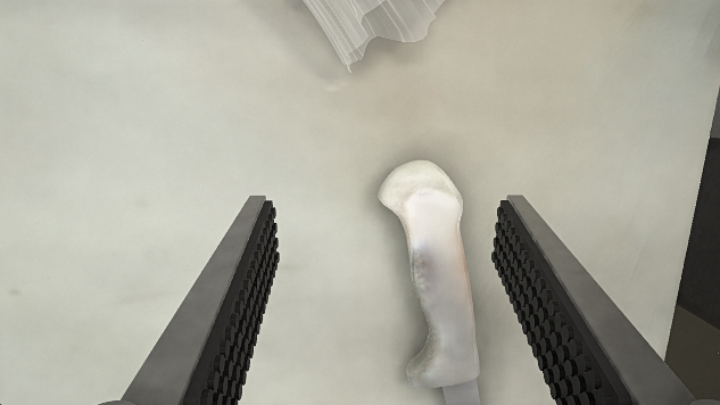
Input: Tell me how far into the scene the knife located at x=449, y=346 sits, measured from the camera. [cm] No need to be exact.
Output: Approximately 27 cm.
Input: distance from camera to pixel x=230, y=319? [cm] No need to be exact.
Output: Approximately 10 cm.
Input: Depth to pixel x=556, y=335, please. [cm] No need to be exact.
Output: Approximately 10 cm.
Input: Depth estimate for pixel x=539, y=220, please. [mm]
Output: Approximately 128 mm.
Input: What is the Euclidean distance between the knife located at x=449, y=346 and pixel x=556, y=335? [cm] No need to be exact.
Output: Approximately 18 cm.
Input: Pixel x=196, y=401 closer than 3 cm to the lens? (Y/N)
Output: N.
